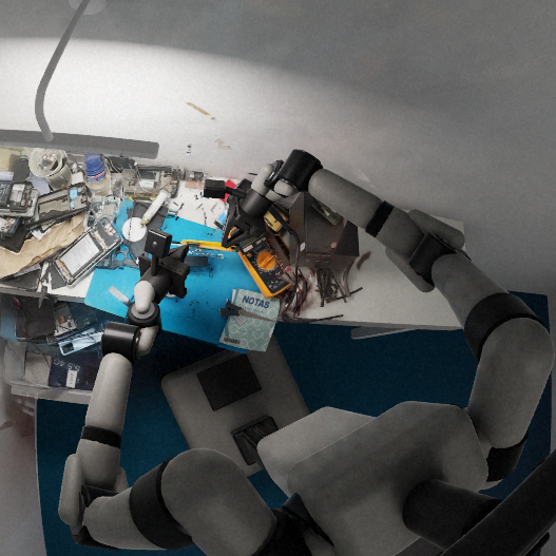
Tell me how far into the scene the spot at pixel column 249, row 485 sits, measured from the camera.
It's about 334 mm away.
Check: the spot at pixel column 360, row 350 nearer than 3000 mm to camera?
yes
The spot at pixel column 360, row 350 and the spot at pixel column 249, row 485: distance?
They're about 1528 mm apart.
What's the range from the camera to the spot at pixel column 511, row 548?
I'd say 194 mm.
